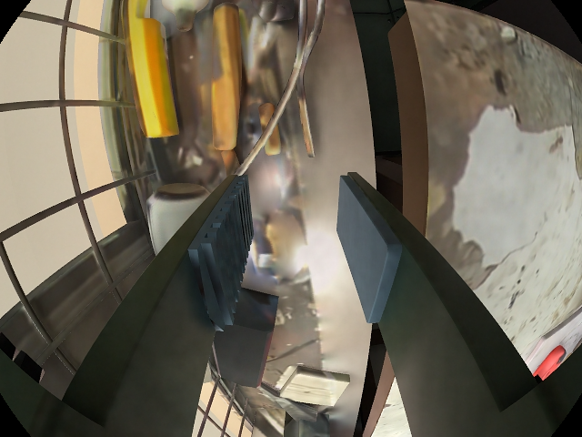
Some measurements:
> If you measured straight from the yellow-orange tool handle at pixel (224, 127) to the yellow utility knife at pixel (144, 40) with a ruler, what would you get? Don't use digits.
Eighty-seven millimetres.
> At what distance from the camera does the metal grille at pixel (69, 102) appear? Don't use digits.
Sixty-nine millimetres.
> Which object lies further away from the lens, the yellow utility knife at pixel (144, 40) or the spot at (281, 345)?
The spot at (281, 345).
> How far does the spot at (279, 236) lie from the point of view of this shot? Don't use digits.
One hundred sixty-three millimetres.
